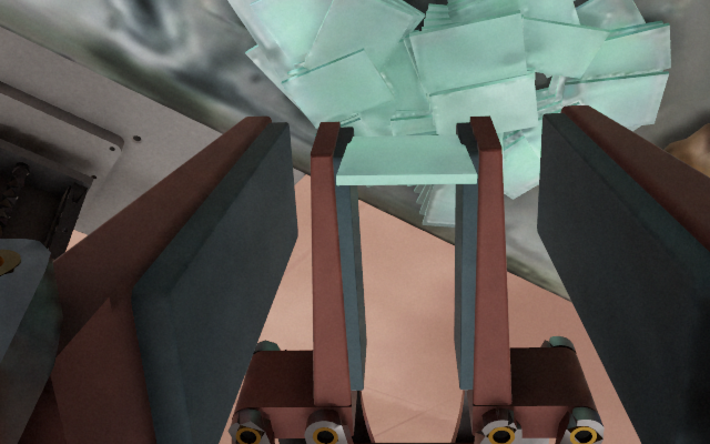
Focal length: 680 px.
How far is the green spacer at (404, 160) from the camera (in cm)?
12.7
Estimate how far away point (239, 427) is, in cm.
16.2
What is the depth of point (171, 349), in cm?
5.4
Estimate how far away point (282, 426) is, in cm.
16.6
